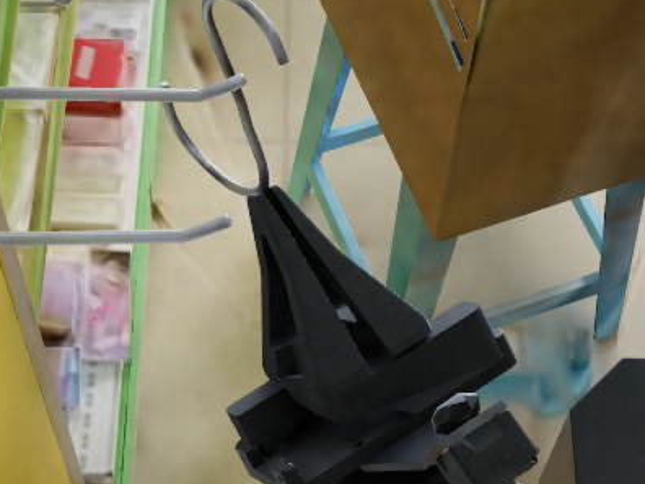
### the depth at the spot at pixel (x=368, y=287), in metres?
0.56 m

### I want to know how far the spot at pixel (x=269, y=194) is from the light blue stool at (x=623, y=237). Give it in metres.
1.21 m

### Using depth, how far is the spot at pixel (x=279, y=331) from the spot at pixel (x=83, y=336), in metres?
1.15 m

